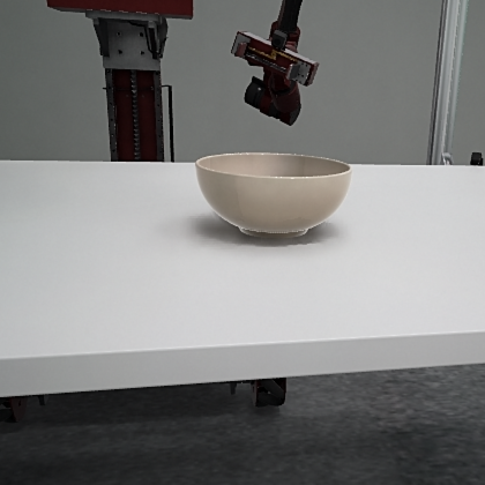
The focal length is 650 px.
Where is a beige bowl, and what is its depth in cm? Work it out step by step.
Location: (270, 199)
Edges: (203, 195), (346, 195)
Size in the image = 346 − 203 = 143 px
True size ≈ 13.3 cm
Depth = focal length × true size ÷ size in the image = 650 × 13.3 ÷ 143 = 60.5 cm
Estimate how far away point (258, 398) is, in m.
1.645
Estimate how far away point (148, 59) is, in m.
1.657
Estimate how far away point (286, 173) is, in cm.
70.4
